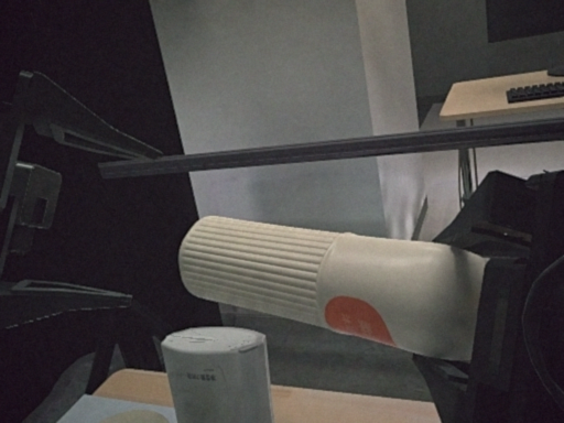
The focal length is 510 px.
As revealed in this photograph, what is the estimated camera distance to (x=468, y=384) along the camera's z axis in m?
0.187

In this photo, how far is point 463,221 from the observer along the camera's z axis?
22.3 centimetres

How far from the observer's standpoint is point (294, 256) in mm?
268

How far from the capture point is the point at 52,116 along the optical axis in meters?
0.269

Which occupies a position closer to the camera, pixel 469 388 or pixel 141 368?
pixel 469 388

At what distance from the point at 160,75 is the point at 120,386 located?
1.049 metres

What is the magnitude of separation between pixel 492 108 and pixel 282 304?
1294 millimetres

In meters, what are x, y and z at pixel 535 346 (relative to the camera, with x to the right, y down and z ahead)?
(0.077, 0.041, 0.155)

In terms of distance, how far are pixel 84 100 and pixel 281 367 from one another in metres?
1.070

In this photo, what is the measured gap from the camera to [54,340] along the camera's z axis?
1.687 m

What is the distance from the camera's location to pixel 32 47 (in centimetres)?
132.7

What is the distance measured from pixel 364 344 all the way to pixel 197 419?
1.356m

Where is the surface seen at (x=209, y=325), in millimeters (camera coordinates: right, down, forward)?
(-259, 410, 1842)

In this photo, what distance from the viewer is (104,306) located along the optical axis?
29.2 cm

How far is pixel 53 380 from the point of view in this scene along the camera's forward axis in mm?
1657

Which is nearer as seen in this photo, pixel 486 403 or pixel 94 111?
pixel 486 403

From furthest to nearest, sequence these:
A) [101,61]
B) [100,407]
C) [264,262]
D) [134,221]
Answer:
[134,221], [101,61], [100,407], [264,262]

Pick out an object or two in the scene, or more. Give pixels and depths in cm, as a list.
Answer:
- cream ribbed bottle [418, 299]: 22.0 cm
